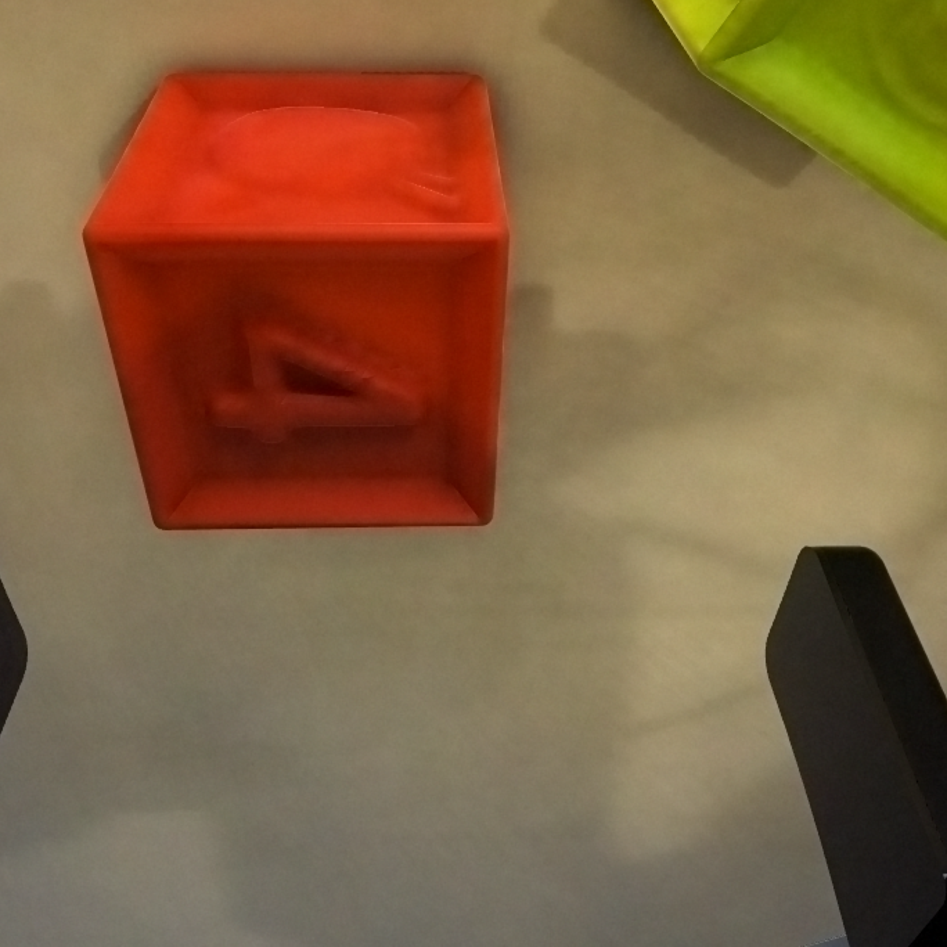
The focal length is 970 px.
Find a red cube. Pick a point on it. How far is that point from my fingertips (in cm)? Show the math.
Where the fingertips would meet: at (394, 502), depth ≈ 11.8 cm
Red cube: at (350, 247), depth ≈ 12.4 cm
Forward = object depth − fingertip depth = 12.4 − 11.8 = 0.6 cm
Right of the fingertips ≈ -0.6 cm
Down from the fingertips ≈ -3.2 cm
Total distance = √(forward² + right² + down²) = √(0.6² + (-0.6)² + (-3.2)²) = 3.3 cm
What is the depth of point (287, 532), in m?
0.236
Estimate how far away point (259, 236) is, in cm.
12.3
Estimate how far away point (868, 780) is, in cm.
8.8
